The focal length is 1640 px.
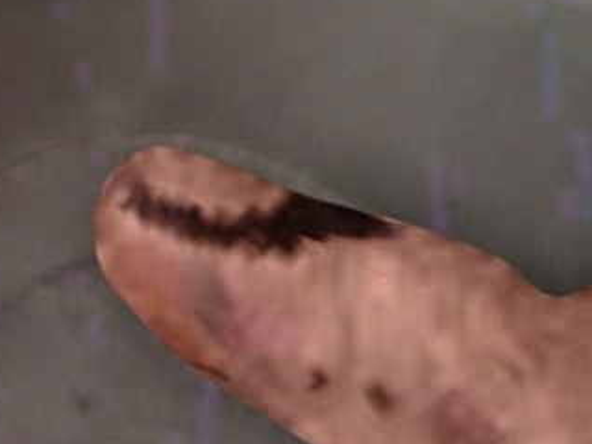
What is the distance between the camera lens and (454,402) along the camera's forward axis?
93 mm

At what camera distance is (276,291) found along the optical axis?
0.095 metres

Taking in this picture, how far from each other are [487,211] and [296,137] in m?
0.018

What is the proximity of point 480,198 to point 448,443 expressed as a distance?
0.052 meters

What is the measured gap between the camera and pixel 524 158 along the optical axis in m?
0.142

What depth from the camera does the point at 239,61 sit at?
14.9 centimetres

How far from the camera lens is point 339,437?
0.097m

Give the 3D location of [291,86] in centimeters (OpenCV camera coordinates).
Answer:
(0.0, -1.2, 14.8)

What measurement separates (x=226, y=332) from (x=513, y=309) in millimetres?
17

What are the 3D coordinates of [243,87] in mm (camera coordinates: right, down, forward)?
(-5, -12, 149)

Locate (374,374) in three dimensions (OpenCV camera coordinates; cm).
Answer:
(0.5, 0.9, 9.5)

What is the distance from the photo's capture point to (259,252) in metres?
0.095

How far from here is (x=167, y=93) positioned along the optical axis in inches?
5.92

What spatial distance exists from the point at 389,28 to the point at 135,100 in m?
0.024

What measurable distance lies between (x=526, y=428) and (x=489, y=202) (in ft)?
0.174

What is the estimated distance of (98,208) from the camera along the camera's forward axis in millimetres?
97

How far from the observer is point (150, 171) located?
96mm
